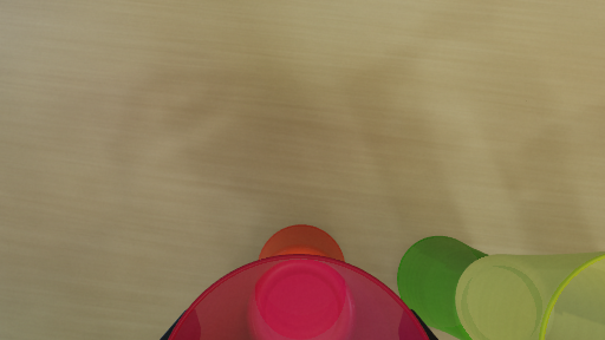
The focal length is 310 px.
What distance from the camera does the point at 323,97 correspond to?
0.955ft

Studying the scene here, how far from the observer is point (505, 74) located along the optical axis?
0.294m

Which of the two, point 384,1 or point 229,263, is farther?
point 384,1

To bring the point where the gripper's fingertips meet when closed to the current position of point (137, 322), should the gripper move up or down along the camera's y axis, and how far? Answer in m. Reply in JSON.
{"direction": "down", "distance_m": 0.075}

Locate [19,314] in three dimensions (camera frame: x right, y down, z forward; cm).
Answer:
(-24.1, 12.3, 26.2)

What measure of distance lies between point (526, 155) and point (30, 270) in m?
0.454

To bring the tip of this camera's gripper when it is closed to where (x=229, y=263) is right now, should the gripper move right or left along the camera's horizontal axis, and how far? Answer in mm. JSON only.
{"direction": "left", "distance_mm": 62}

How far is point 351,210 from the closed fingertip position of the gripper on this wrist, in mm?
169

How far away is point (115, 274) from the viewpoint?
0.874 feet

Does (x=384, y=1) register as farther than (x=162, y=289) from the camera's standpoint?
Yes

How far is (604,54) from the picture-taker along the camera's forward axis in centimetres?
29.7

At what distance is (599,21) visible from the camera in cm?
30.2

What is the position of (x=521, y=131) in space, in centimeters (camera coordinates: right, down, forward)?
(20.4, -3.6, 28.5)

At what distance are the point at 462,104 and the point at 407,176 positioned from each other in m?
0.089

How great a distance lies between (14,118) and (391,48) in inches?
14.35

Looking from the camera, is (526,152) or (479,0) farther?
(479,0)

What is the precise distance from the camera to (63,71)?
0.971 ft

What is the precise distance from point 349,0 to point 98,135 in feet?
0.900

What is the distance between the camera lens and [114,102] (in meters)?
0.291

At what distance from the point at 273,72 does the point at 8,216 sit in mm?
272

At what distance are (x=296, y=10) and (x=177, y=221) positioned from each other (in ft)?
0.763

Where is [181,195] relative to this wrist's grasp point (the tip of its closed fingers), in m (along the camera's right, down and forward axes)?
(-0.108, -0.032, 0.164)

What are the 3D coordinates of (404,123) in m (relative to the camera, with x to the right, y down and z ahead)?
(0.096, -0.044, 0.287)

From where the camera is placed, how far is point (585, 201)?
275mm

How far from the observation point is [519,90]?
291 millimetres
